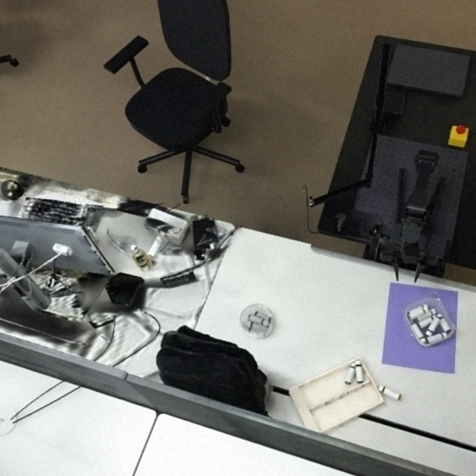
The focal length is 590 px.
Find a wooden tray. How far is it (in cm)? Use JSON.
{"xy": [342, 403], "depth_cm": 208.9}
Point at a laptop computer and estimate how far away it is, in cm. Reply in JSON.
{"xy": [448, 78], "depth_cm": 272.2}
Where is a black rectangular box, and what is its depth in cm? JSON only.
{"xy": [207, 237], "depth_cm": 241.2}
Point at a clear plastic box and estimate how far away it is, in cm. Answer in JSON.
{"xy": [423, 322], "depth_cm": 214.3}
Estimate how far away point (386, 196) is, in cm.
244.1
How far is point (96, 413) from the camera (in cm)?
214.1
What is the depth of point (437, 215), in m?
2.386
